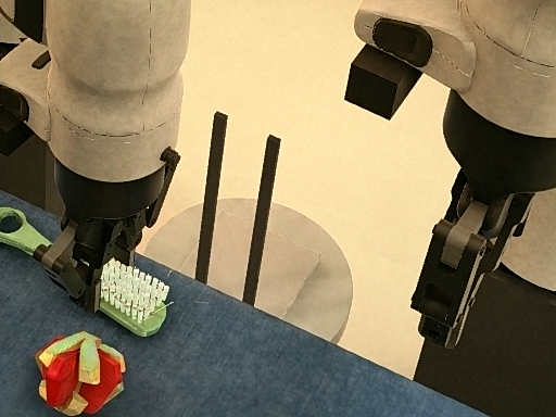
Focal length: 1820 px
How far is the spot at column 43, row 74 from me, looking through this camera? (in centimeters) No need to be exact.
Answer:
119
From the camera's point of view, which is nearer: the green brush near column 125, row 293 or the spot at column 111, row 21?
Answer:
spot at column 111, row 21
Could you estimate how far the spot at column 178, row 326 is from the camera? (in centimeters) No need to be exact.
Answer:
134
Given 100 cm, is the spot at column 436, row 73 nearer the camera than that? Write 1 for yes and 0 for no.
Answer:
1
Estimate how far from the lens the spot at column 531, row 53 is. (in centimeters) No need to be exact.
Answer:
81
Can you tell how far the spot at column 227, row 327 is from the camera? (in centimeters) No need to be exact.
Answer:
134
